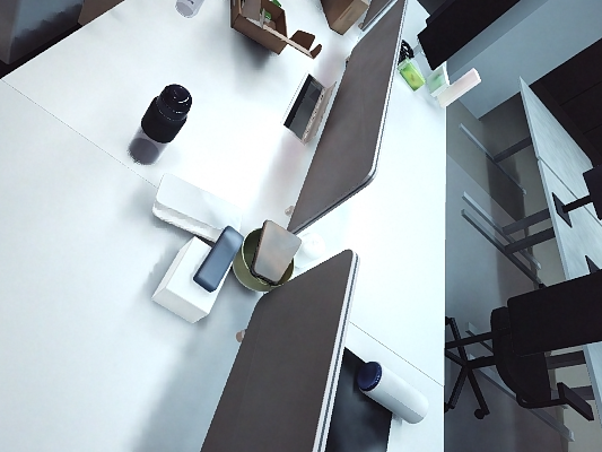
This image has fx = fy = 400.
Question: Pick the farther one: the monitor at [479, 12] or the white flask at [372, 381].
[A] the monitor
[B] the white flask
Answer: A

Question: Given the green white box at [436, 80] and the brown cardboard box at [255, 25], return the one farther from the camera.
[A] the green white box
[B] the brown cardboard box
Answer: A

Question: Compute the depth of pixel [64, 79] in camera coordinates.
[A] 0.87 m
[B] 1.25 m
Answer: A

